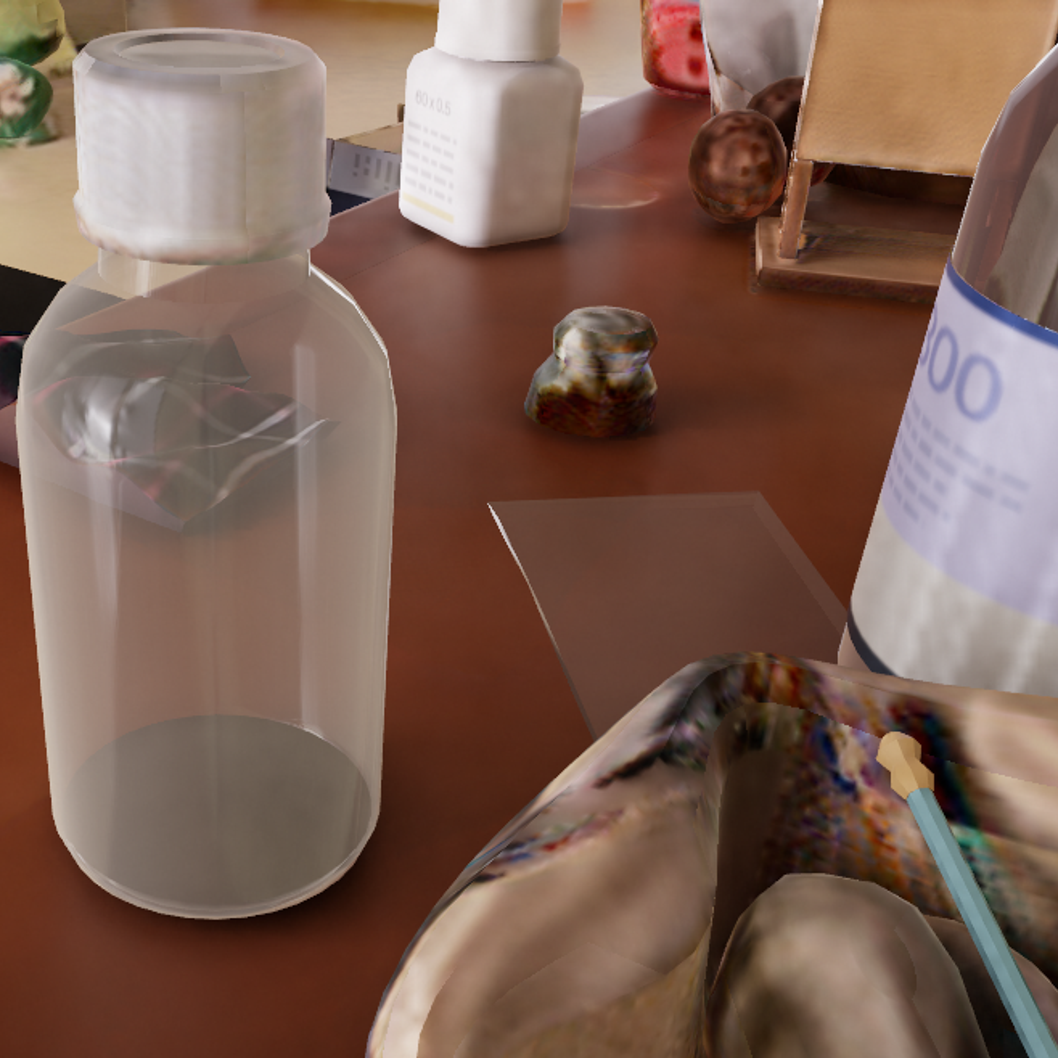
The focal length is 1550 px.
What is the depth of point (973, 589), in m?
0.21
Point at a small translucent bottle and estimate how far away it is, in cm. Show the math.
Pixel: (250, 751)
Endpoints: (30, 582), (388, 585)
Size in pixels = sqrt((388 - 30)^2 + (585 - 582)^2) = 358 px
True size ≈ 4.4 cm
Depth = focal length * true size / size in pixels = 1550 * 4.4 / 358 = 19.1 cm
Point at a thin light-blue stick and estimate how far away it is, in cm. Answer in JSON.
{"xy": [901, 764], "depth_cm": 16.5}
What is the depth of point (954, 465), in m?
0.21
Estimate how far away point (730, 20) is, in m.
0.54
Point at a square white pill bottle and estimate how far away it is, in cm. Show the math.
Pixel: (510, 166)
Endpoints: (484, 247), (496, 61)
Size in pixels = sqrt((496 - 484)^2 + (247 - 61)^2) = 186 px
True size ≈ 5.1 cm
Depth = focal length * true size / size in pixels = 1550 * 5.1 / 186 = 42.5 cm
